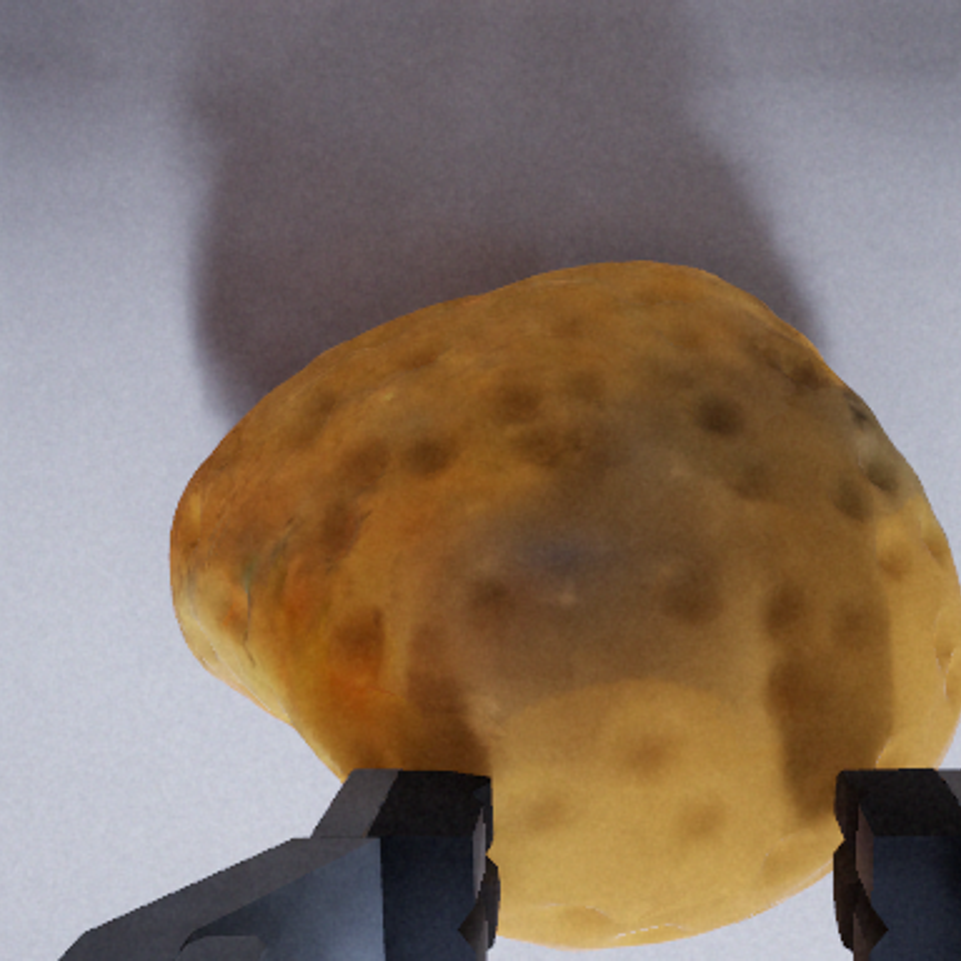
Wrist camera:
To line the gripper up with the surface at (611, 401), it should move 0.006 m left and 0.044 m up.
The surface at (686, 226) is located 0.119 m from the end effector's fingertips.
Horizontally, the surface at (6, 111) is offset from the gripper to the left.
